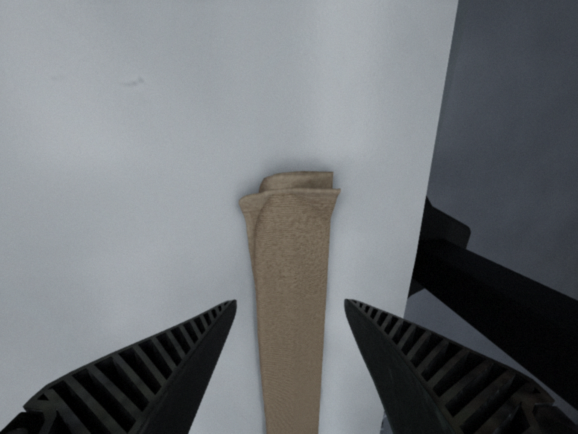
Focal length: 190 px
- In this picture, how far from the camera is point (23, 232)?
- 16.9 cm
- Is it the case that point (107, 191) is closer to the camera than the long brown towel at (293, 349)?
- Yes
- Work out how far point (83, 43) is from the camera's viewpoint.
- 13.8 cm
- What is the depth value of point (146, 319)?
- 21.6 cm
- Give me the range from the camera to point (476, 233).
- 127.7 cm
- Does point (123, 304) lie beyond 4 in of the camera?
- Yes
